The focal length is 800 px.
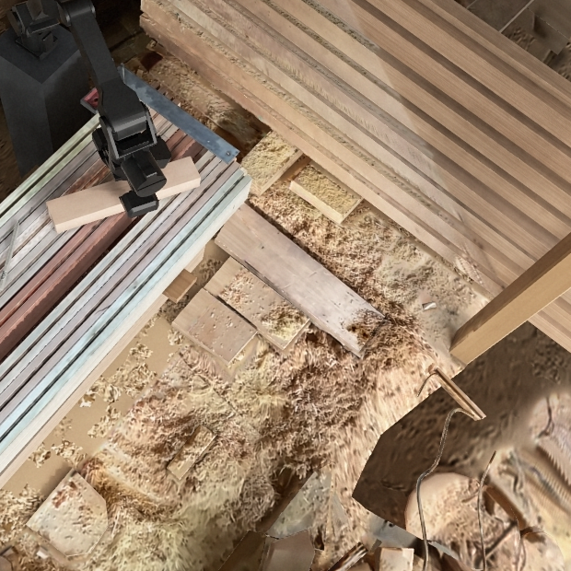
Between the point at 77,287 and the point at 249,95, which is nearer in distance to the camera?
the point at 77,287

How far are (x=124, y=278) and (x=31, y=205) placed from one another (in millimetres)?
229

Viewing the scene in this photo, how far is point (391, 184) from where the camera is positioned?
5.680ft

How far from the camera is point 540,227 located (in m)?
1.572

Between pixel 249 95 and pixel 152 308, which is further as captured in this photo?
pixel 249 95

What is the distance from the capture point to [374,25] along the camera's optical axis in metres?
1.412

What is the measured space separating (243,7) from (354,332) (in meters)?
0.724

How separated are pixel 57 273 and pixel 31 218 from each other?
12.4 centimetres

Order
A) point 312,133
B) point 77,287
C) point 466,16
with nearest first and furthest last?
1. point 466,16
2. point 77,287
3. point 312,133

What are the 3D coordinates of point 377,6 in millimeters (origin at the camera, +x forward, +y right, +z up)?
(1379, 158, 481)

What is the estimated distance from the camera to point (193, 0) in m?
1.715

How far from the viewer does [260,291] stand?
1.777 meters

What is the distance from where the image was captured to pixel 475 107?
1407mm

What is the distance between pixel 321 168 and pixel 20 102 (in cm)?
69.5

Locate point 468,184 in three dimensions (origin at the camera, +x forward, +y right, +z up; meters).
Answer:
(1.580, 0.362, 0.200)

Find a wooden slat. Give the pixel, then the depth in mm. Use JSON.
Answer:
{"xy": [59, 349], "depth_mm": 1458}

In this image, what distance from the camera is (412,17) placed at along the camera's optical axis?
134.7 centimetres

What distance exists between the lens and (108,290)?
59.67 inches
